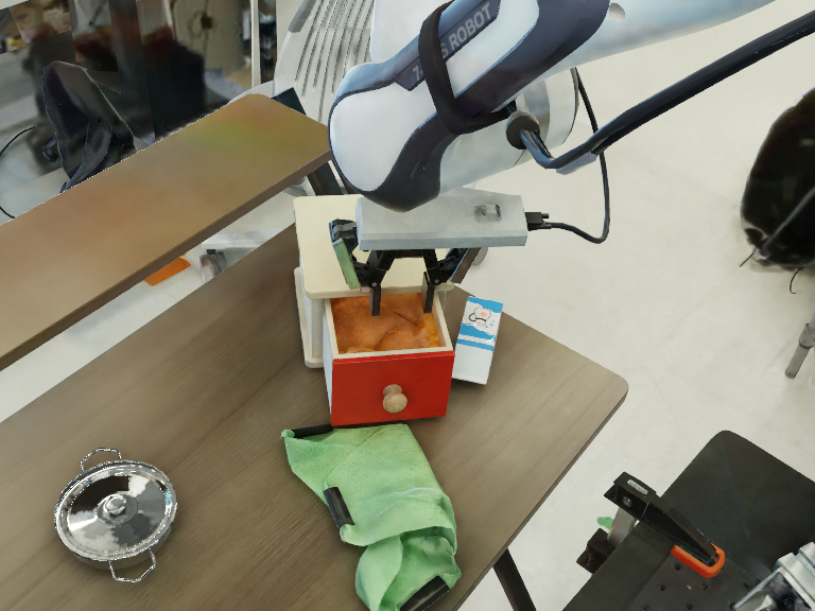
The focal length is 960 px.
The breadth of the silver pot lid is about 10 cm.
The distance between the camera and the backpack at (80, 124) comes out to 216 cm.
